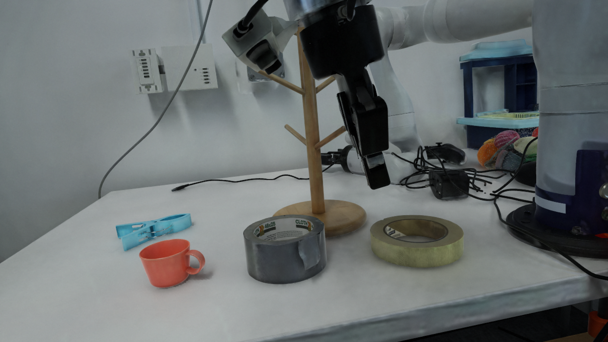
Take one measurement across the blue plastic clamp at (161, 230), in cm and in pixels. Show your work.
Actual span ≈ 11.8 cm
Opposite edges: (121, 238), (191, 225)
Span in the image = sqrt((191 - 121)^2 + (238 - 225)^2) = 71 px
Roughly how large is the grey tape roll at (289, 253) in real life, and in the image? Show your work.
Actual span ≈ 9.7 cm
Opposite edges: (245, 253), (325, 244)
Span in the image = sqrt((325 - 245)^2 + (253 - 244)^2) = 81 px
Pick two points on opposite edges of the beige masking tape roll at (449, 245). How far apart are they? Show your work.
Actual span ≈ 11.0 cm
Opposite edges: (370, 241), (463, 241)
Span in the image = 463 - 370 = 93 px
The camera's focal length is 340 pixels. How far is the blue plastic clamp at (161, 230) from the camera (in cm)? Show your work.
Distance = focal length * actual span / span in the image = 340 * 11.8 / 71 = 56.5 cm
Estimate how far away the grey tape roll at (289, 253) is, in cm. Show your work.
Distance = focal length * actual span / span in the image = 340 * 9.7 / 81 = 40.7 cm
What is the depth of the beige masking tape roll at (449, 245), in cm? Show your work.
Distance = focal length * actual span / span in the image = 340 * 11.0 / 93 = 40.2 cm
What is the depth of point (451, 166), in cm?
91.6
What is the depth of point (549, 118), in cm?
41.5
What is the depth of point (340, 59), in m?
0.30
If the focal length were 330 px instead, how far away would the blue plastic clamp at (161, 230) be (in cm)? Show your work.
Distance = focal length * actual span / span in the image = 330 * 11.8 / 71 = 54.8 cm
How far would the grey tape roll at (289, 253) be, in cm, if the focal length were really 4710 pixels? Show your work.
Distance = focal length * actual span / span in the image = 4710 * 9.7 / 81 = 564.0 cm
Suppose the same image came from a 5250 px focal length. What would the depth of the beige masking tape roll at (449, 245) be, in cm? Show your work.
Distance = focal length * actual span / span in the image = 5250 * 11.0 / 93 = 621.0 cm
